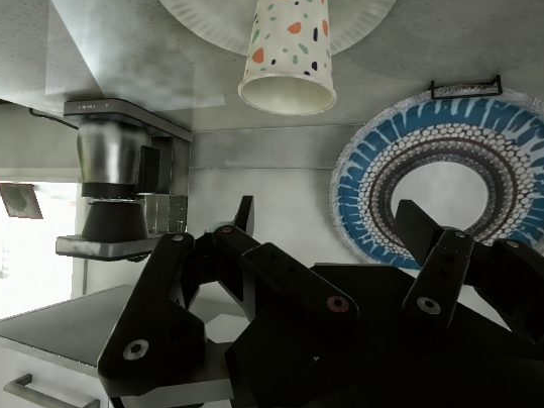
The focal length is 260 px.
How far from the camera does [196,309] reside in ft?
2.330

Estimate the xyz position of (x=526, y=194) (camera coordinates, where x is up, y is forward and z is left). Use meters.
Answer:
(0.017, 0.449, -0.459)

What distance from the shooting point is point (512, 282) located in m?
0.105

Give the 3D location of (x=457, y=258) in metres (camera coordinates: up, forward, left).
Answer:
(-0.019, 0.088, -0.065)

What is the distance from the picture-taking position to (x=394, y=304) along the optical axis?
0.078 m

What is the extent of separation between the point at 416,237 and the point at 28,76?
67.5 centimetres

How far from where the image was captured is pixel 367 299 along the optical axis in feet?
0.263

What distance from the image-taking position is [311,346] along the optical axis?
0.214 feet

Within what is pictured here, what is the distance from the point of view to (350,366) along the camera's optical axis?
6.0 centimetres

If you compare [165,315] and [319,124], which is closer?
[165,315]

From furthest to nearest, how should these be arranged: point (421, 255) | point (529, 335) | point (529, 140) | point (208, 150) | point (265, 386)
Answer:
point (208, 150) > point (529, 140) > point (421, 255) > point (529, 335) > point (265, 386)

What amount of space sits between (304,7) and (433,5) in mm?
158

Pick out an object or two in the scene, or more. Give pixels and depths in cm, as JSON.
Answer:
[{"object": "patterned paper cup", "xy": [303, 48], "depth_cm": 20.1}, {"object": "steel coffee carafe", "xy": [114, 167], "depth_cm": 60.1}, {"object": "plate stand", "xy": [431, 85], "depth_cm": 40.2}]

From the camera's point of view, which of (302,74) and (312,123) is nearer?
(302,74)

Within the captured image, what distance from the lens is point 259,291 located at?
94mm

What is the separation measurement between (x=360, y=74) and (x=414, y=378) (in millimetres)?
449

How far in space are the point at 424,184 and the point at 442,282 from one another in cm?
49.4

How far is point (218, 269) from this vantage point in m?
0.110
